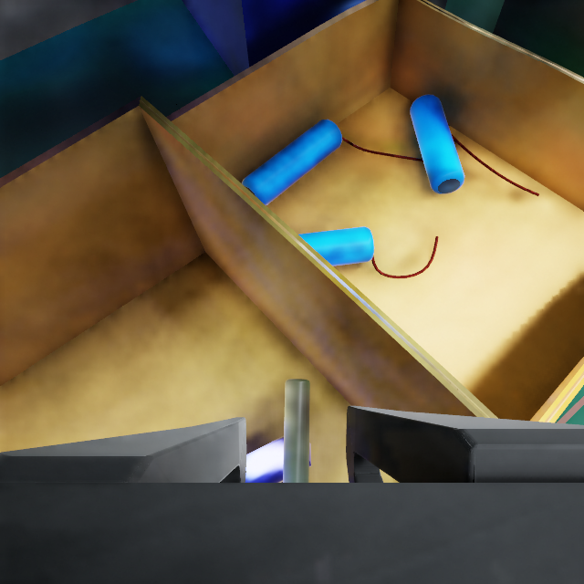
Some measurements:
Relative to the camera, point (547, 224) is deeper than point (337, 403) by 36 millimetres.
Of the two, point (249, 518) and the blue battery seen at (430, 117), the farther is the blue battery seen at (430, 117).
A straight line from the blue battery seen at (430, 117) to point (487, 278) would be 86 millimetres long.
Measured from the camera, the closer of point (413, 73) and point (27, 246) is point (27, 246).
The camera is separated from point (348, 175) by 241 millimetres.
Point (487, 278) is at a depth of 213 millimetres.
